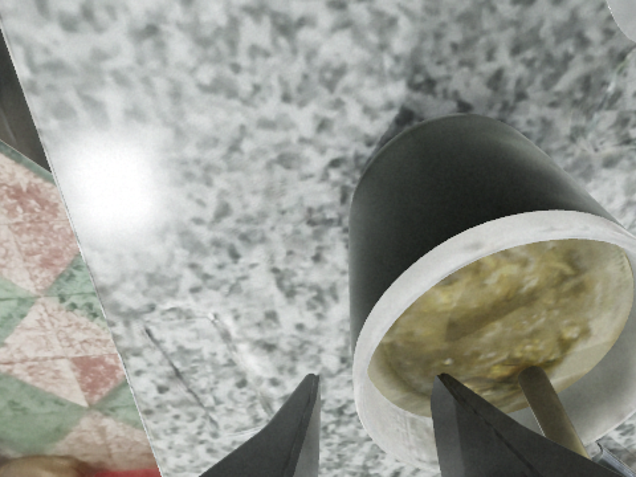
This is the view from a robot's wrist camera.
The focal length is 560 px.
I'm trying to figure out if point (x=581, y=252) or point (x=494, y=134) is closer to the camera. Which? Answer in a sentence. That's point (x=581, y=252).
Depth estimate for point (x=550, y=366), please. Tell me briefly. Close to 14.7 cm.
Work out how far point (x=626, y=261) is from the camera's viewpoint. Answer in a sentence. The depth is 12.8 cm.
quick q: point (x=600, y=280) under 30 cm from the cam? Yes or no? Yes.
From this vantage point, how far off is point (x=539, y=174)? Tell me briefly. Roughly 12.8 cm from the viewpoint.
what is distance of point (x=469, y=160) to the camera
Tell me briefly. Somewhere near 13.7 cm.
